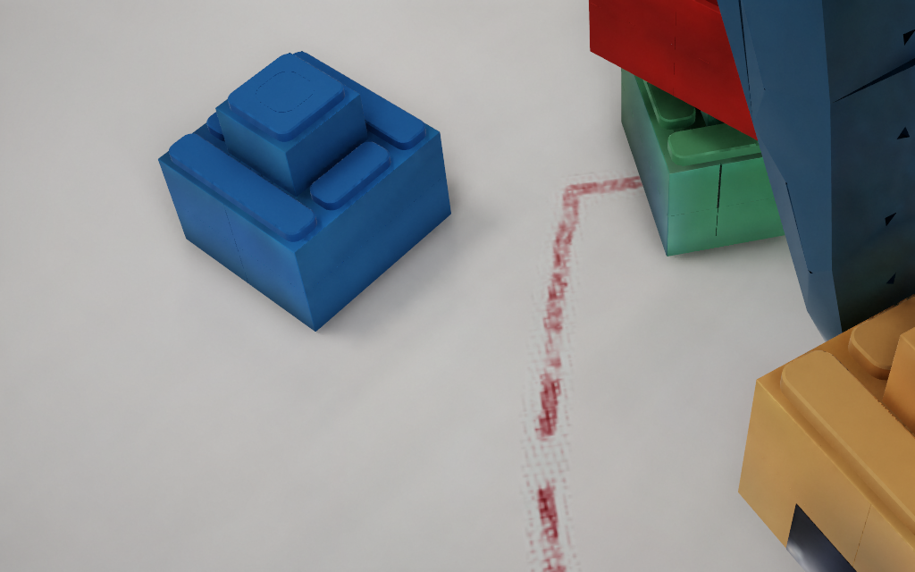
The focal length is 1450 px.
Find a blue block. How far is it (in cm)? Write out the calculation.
Position in the image: (311, 231)
Edge pixels: (231, 92), (387, 269)
Apparent size = √((387 − 231)² + (269 − 92)²) = 236 px
Actual size ≈ 3.8 cm
Depth = focal length × actual size / apparent size = 1450 × 3.8 / 236 = 23.3 cm
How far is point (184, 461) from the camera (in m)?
0.216
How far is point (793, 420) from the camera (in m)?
0.131
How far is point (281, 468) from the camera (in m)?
0.214
